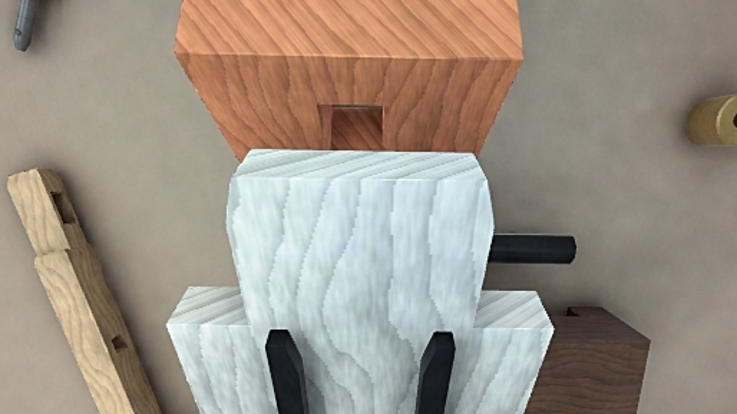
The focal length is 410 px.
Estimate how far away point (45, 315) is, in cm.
25.8
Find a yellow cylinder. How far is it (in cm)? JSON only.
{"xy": [731, 125], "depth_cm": 21.1}
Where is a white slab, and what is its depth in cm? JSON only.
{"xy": [366, 338], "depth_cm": 8.2}
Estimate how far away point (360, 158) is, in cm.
6.9
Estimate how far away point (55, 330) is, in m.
0.261
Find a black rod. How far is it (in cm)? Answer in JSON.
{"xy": [509, 249], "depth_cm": 21.2}
